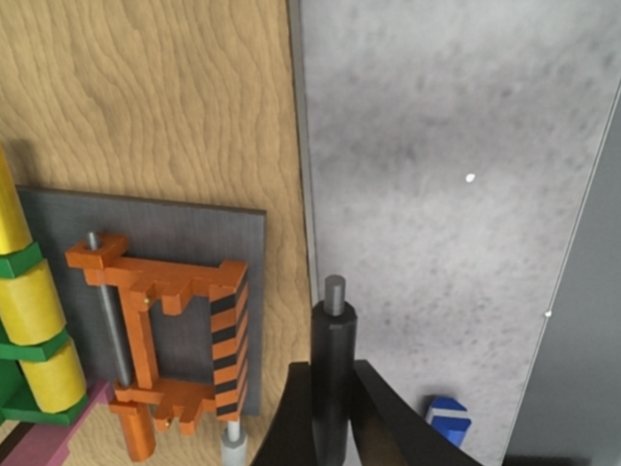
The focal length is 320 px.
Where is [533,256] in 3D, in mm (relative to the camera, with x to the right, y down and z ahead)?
(102, 11, 150)

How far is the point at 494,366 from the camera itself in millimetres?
180

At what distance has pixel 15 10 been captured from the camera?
12.6 cm

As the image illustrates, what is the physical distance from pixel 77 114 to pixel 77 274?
0.272 ft

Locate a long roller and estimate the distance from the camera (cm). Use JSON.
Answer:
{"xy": [333, 429], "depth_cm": 10.9}

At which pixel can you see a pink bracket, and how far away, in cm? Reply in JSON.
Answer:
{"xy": [32, 449], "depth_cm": 16.4}

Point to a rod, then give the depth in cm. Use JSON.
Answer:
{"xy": [143, 434], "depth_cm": 19.9}

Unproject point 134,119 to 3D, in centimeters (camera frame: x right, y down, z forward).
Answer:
(-7.8, -5.0, 14.1)

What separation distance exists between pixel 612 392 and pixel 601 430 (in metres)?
0.049

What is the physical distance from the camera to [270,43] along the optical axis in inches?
4.96

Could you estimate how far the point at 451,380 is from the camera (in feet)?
0.614

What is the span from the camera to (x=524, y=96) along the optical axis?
12.2 cm

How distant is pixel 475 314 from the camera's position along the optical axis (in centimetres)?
16.6

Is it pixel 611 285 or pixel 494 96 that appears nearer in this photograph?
pixel 494 96

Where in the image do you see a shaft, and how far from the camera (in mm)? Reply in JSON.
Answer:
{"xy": [3, 231], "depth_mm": 129}

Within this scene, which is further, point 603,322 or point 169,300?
point 603,322

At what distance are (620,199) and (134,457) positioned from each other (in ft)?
1.146

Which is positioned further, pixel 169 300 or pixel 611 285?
pixel 611 285

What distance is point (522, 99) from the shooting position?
12.3 cm

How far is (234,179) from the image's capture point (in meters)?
0.151

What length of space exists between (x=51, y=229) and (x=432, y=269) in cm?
18.9
